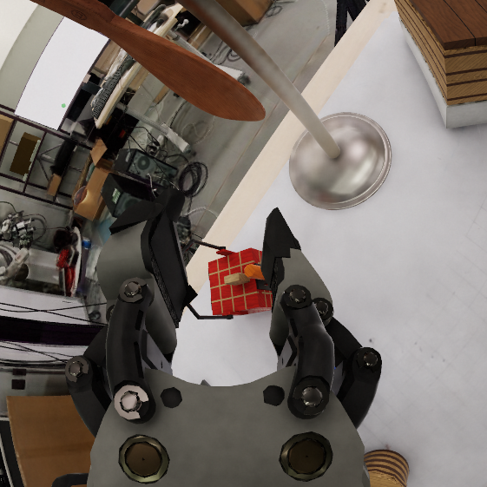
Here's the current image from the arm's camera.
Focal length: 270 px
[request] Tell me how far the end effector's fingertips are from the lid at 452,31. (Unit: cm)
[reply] 26.0cm.
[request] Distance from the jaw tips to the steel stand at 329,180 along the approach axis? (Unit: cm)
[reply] 17.6cm.
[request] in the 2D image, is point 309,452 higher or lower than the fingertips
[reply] Lower.
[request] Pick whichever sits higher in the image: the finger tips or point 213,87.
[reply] Point 213,87.
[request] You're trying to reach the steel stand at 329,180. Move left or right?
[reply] Right.
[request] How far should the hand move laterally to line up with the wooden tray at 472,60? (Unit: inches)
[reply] 8.8in to the right.
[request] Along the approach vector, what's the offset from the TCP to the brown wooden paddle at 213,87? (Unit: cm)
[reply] 9.4cm.
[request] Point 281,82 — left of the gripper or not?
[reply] No.
